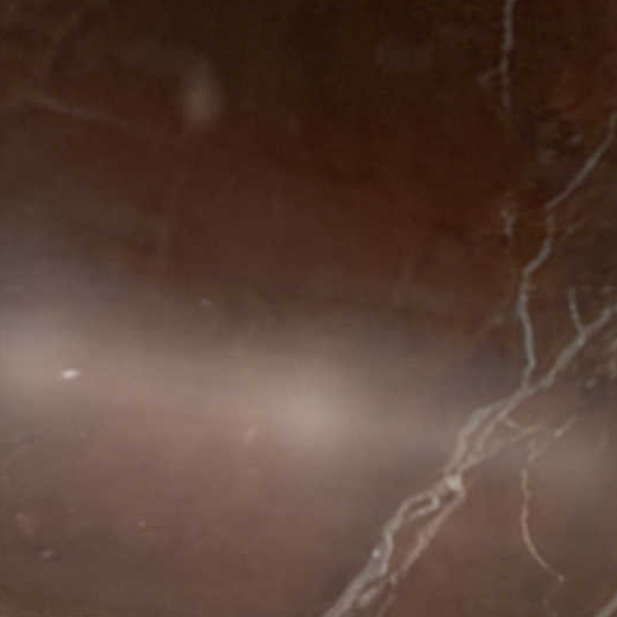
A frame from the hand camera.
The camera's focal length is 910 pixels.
1. Depth reading at point (x=82, y=554)?
1) 223 millimetres 2) 159 millimetres
2
2. i need the depth for point (x=124, y=580)
1) 84 millimetres 2) 309 millimetres 3) 161 millimetres 4) 44 millimetres
3
3. Estimate the camera's range to point (x=484, y=252).
1) 144 millimetres 2) 79 millimetres 3) 24 millimetres 4) 44 millimetres
1
4. What's the distance to point (x=402, y=116) from the camera position?
1) 20 millimetres 2) 71 millimetres 3) 38 millimetres 4) 135 millimetres
4
5. Camera-to-point (x=575, y=303) range?
1) 81 millimetres 2) 270 millimetres 3) 148 millimetres 4) 492 millimetres
3
6. I need to know if point (x=55, y=99) is closer than 200 millimetres to the camera.
1) No 2) Yes
2
7. What's the camera depth reading for point (x=320, y=329)?
1) 147 millimetres 2) 255 millimetres
1
